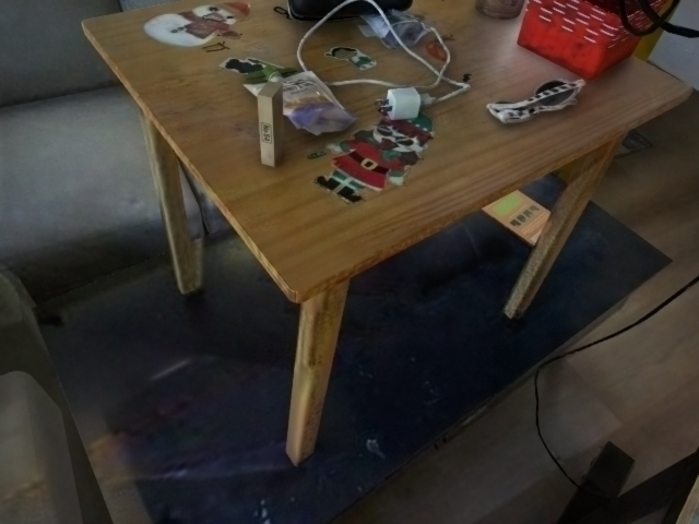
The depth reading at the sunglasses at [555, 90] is 56.6 cm.
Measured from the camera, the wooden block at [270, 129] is 44.6 cm away.
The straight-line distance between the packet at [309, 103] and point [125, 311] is 67.1 cm.
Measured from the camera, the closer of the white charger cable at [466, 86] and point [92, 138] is the white charger cable at [466, 86].
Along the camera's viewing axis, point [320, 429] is 86.3 cm out.
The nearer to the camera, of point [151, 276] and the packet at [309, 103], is the packet at [309, 103].
